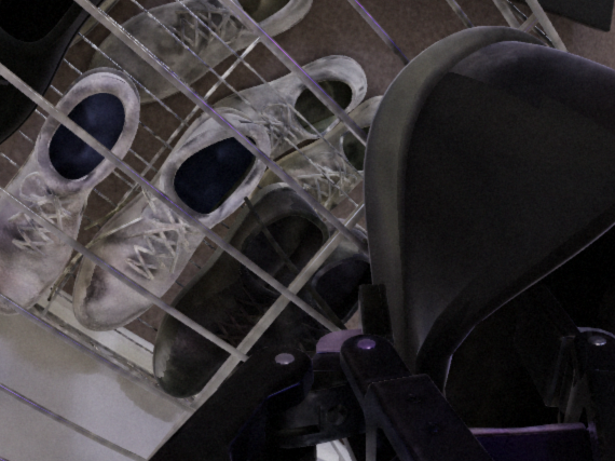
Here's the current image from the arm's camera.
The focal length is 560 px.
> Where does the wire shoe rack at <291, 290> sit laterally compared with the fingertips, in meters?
left 0.053 m
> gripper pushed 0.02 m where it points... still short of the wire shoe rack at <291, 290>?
yes
